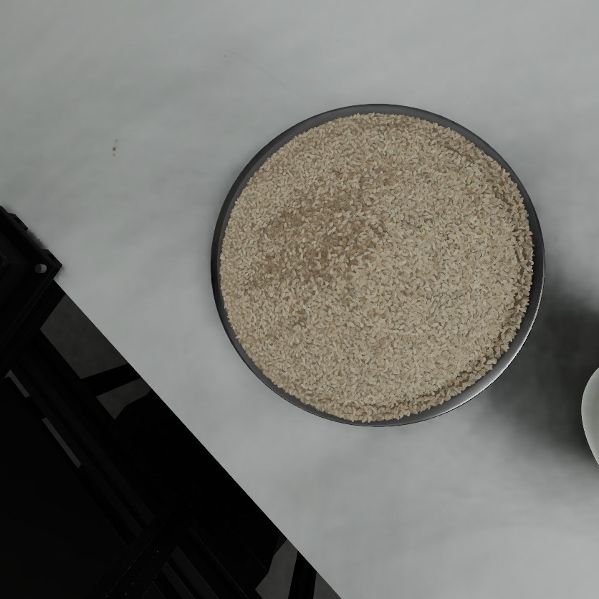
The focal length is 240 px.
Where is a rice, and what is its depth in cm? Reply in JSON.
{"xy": [396, 272], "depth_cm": 14.4}
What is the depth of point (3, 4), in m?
0.33
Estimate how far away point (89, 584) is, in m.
0.24
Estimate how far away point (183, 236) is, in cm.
24.3
